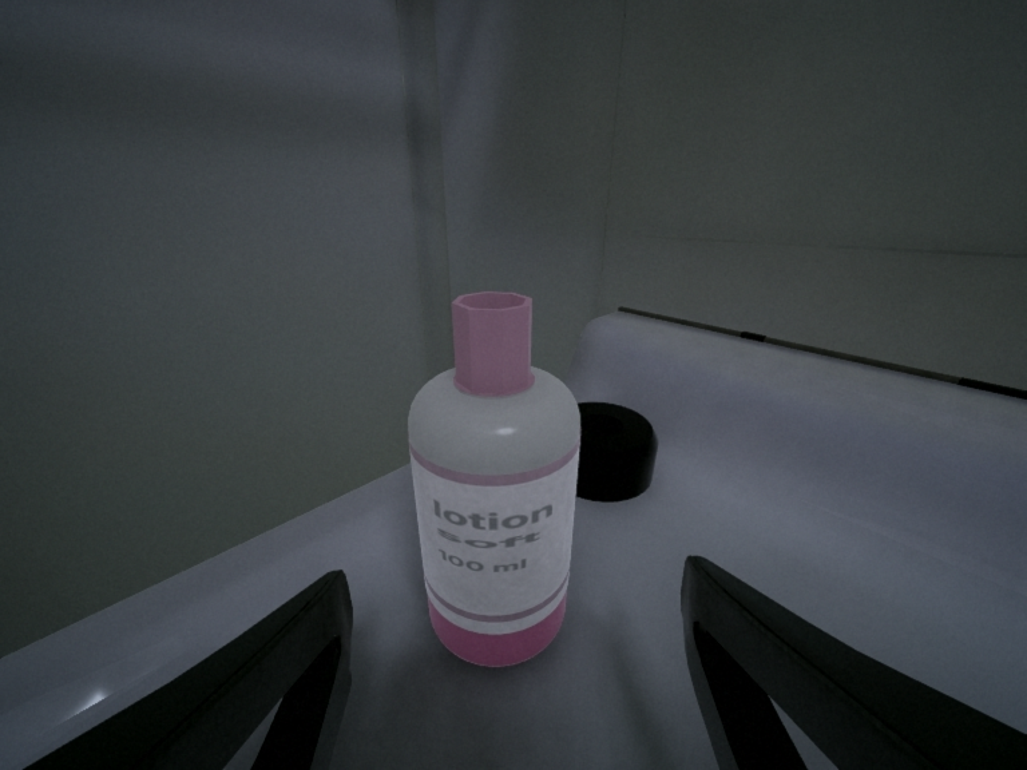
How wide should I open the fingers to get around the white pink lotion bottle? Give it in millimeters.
39 mm
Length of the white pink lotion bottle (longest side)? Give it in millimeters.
100 mm
